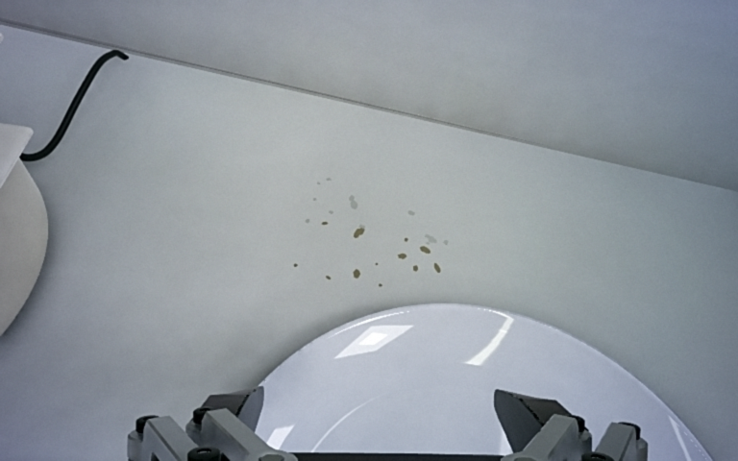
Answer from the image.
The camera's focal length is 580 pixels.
Tell me the sideways offset of the spot at pixel column 601, row 409 relative to the end effector. Answer in inches. Just the number. Use signs: + is right.

+5.8

Please say if the spot at pixel column 727, row 117 is on the left or right of the tool.

right

Relative to the hand, does the spot at pixel column 339, row 358 fall on the left or right?

left

How far does the TCP still need to travel forward to reach the level of the spot at pixel column 339, row 358? Answer in inches. Just the number.

5.5

